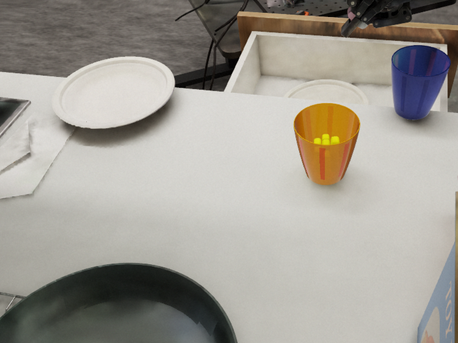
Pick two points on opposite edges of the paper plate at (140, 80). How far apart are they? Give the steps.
Physical size ≈ 17.9 cm
Opposite edges: (52, 108), (174, 77)
Size in pixels = √((174 - 52)² + (108 - 77)²) = 126 px
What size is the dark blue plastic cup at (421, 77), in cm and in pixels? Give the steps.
Physical size ≈ 10.0 cm
Opposite edges: (421, 45), (421, 118)
Size in pixels = 118 - 45 = 73 px
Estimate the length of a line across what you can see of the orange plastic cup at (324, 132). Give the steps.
Physical size ≈ 9.9 cm
Opposite edges: (312, 181), (332, 103)
Size in pixels = √((332 - 312)² + (181 - 103)²) = 81 px
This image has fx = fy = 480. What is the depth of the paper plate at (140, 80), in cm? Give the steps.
Distance = focal length · physical size / size in pixels = 480 · 17.9 / 126 = 68.2 cm
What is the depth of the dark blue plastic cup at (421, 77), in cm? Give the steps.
Distance = focal length · physical size / size in pixels = 480 · 10.0 / 73 = 65.8 cm
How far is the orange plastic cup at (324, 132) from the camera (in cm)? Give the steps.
Distance = focal length · physical size / size in pixels = 480 · 9.9 / 81 = 58.7 cm
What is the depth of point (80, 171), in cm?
64.8
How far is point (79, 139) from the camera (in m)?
0.689
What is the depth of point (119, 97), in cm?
72.8
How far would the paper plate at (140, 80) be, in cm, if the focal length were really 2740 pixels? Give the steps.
Distance = focal length · physical size / size in pixels = 2740 · 17.9 / 126 = 389.3 cm
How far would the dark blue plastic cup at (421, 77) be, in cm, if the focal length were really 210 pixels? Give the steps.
Distance = focal length · physical size / size in pixels = 210 · 10.0 / 73 = 28.8 cm
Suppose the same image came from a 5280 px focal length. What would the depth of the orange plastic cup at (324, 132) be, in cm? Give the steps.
Distance = focal length · physical size / size in pixels = 5280 · 9.9 / 81 = 645.3 cm
